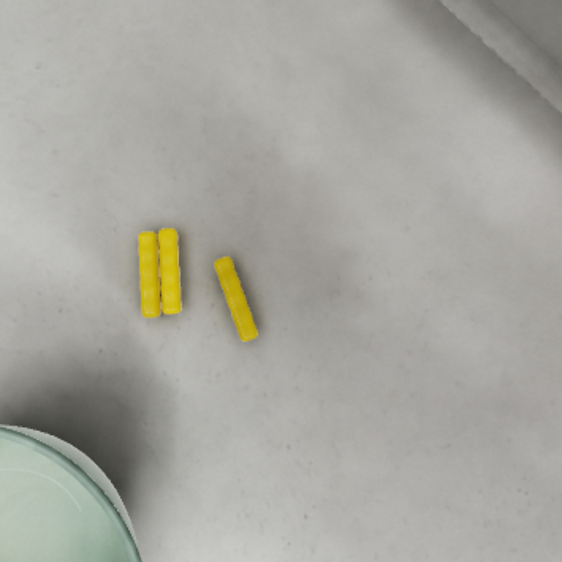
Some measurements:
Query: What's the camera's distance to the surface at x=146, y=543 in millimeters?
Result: 260
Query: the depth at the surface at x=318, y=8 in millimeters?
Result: 283
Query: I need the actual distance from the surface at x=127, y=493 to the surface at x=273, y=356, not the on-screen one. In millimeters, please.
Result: 119
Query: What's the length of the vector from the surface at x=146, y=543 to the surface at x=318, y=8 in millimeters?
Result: 357
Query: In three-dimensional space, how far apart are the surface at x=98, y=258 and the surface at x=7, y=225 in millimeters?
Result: 63
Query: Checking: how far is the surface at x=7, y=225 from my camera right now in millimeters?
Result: 247
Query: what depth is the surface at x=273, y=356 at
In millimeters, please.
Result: 274
